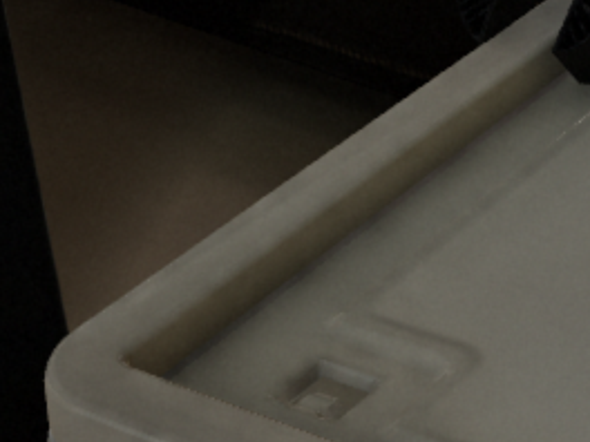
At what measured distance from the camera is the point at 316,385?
1.708ft

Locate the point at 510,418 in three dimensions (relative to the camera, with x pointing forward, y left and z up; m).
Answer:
(0.487, -0.055, -0.051)

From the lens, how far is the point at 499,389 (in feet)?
1.635

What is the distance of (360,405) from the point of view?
0.504 m

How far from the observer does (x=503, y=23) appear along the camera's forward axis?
0.661 metres

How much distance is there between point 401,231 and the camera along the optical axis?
22.90 inches

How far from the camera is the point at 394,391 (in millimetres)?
508

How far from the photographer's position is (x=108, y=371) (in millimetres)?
498

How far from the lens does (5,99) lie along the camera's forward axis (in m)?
0.888

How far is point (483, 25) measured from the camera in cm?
65.3

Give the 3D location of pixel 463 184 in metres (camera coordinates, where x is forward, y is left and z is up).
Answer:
(0.603, -0.054, 0.012)

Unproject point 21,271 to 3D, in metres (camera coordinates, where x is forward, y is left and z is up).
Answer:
(0.923, 0.131, -0.024)
